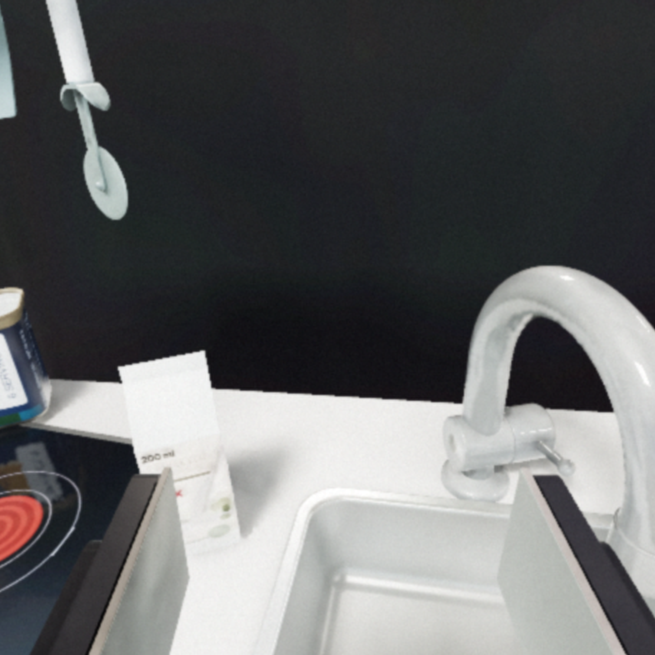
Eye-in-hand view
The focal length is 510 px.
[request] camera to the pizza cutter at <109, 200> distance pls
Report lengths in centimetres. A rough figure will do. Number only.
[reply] 29
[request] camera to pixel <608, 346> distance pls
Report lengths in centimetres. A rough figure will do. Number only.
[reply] 17
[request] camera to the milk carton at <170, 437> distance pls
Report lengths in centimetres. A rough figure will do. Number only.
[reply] 23
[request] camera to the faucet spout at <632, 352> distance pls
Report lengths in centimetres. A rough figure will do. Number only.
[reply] 16
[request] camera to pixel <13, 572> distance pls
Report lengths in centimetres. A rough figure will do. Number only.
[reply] 25
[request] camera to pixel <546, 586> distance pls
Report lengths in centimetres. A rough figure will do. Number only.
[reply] 9
